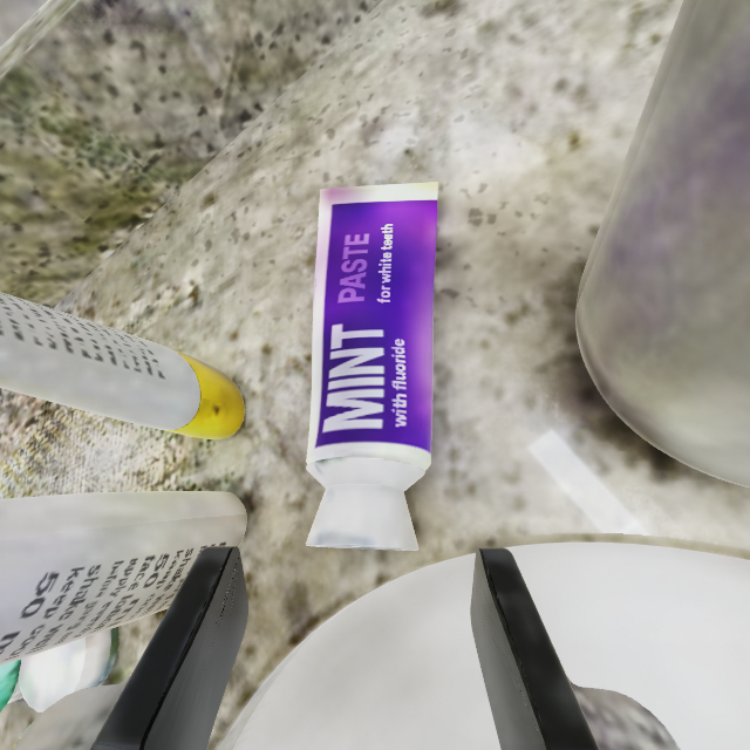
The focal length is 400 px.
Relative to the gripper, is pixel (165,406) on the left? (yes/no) Yes
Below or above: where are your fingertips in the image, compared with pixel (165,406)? Below
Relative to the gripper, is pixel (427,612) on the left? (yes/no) No
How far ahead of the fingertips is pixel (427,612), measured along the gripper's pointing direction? 8.9 centimeters
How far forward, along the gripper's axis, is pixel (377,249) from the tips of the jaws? 8.6 centimeters
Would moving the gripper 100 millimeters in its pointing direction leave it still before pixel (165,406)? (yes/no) No
